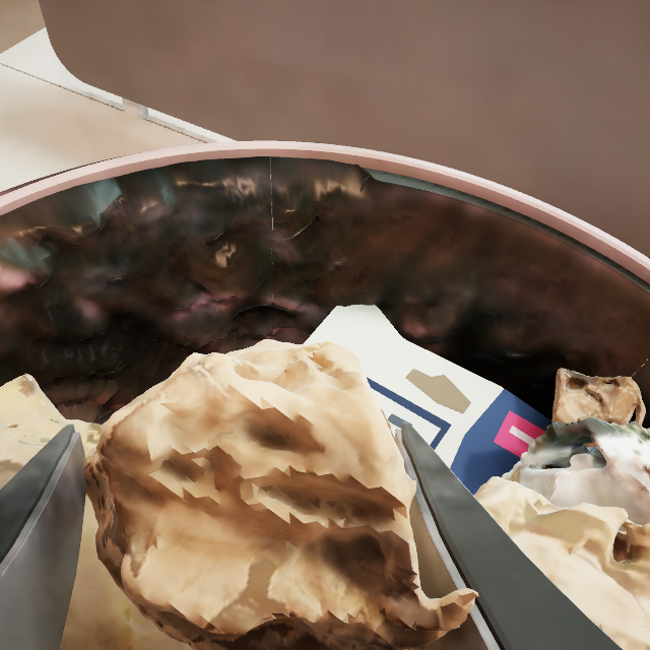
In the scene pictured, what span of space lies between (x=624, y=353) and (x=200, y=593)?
0.139 m

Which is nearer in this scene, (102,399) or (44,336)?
(44,336)

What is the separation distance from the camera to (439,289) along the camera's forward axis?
201mm

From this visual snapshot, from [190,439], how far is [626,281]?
0.139 metres

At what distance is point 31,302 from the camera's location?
0.586ft

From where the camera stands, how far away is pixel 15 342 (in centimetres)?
18.0

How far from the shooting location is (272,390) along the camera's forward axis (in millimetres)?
76

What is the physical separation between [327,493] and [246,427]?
0.040ft

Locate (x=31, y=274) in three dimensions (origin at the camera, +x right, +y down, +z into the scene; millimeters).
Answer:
(-77, -13, 173)

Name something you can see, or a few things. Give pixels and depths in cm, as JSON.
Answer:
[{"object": "round pink-rimmed container", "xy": [496, 195], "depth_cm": 18.7}]

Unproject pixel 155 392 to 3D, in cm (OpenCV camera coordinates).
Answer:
(-1.9, 0.8, 7.4)

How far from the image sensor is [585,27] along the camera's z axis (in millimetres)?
387

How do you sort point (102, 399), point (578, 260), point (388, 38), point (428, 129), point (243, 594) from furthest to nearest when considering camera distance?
point (428, 129) > point (388, 38) > point (102, 399) > point (578, 260) > point (243, 594)

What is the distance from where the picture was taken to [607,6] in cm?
37.3

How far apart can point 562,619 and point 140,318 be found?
159 millimetres

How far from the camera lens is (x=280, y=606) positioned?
0.074m

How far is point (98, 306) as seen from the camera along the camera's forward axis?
7.65 inches

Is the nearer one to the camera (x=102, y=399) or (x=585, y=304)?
(x=585, y=304)
